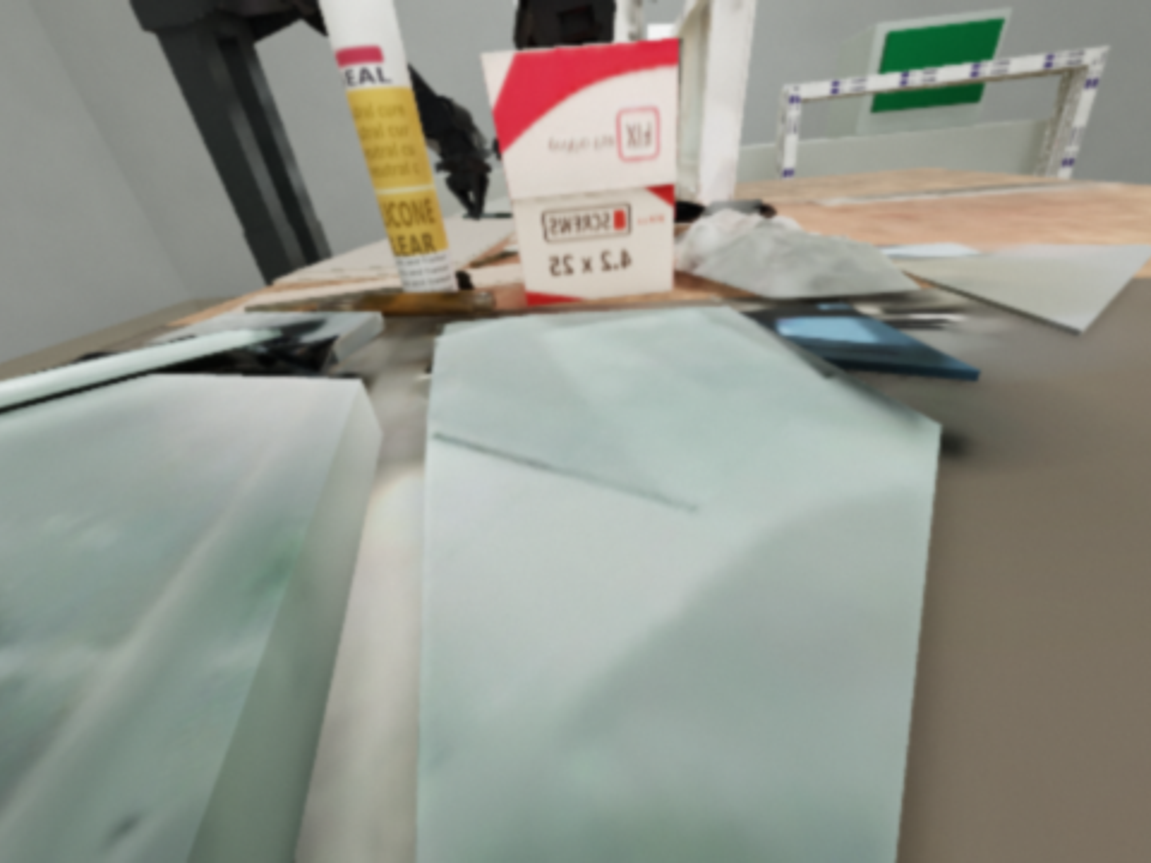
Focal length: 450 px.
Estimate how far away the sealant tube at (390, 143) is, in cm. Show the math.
Real span: about 4.9 cm
Opposite edges: (362, 152), (424, 134)
Span in the image = sqrt((424 - 362)^2 + (152 - 134)^2) = 65 px
Depth = focal length * real span / span in the image = 450 * 4.9 / 65 = 33.9 cm
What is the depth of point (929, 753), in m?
0.095
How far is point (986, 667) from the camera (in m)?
0.109
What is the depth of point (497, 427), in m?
0.191
